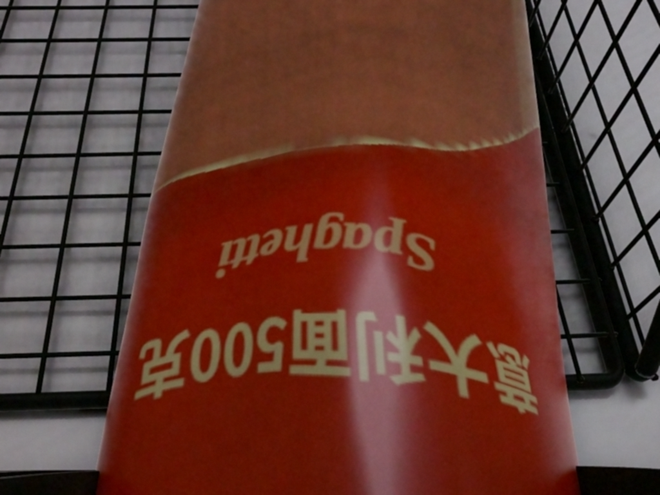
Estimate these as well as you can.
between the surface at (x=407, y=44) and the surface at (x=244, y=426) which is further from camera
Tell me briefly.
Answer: The surface at (x=407, y=44) is further.
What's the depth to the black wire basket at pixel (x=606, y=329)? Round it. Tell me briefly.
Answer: Approximately 5 inches.
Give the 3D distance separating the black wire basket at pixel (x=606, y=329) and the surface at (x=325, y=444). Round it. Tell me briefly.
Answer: About 3 inches, straight-line.
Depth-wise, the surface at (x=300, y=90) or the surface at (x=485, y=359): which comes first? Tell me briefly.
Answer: That's the surface at (x=485, y=359).
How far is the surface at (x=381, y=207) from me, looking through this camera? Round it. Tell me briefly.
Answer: I'd estimate 4 inches.
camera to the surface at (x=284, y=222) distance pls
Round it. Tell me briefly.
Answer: Roughly 4 inches from the viewpoint.
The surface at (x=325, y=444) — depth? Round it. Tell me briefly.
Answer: Roughly 3 inches.
